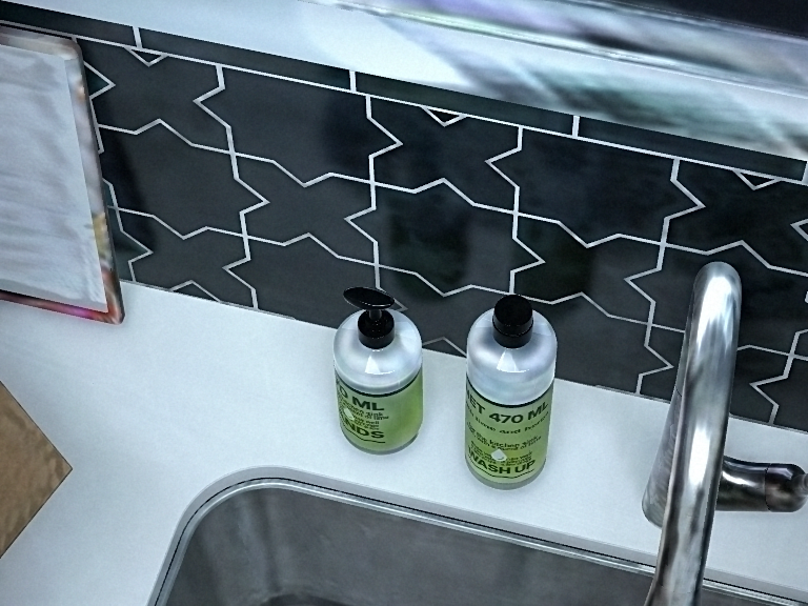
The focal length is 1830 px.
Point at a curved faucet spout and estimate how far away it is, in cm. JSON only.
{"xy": [710, 320], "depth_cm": 106.3}
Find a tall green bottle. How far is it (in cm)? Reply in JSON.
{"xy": [506, 410], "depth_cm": 132.3}
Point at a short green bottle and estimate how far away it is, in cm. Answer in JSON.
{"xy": [367, 420], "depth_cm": 140.0}
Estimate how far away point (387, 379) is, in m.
1.352
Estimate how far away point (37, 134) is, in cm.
136.1
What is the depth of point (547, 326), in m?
1.306
